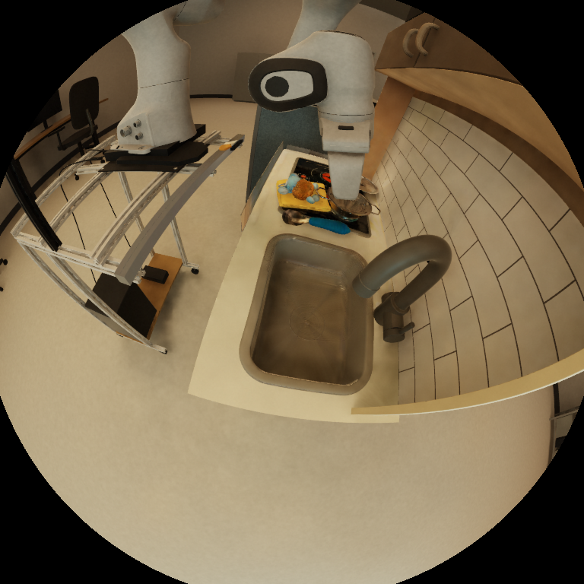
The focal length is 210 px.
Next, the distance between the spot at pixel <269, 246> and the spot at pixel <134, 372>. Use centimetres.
89.8

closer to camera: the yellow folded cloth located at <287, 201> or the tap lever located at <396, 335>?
tap lever

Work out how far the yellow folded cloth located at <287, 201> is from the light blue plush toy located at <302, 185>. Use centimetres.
4.3

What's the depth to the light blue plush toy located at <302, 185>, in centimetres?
38.1

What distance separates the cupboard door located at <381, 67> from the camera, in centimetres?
22.5

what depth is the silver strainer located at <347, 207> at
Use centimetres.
43.0

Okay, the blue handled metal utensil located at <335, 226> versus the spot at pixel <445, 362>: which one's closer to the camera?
spot at pixel <445, 362>

